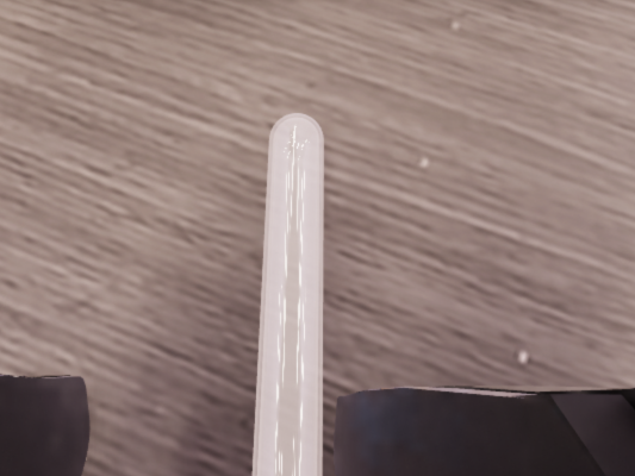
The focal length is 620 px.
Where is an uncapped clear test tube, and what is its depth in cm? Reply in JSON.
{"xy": [286, 473], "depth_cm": 10.0}
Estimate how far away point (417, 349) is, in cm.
12.0
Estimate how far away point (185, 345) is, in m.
0.121
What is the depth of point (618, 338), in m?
0.120
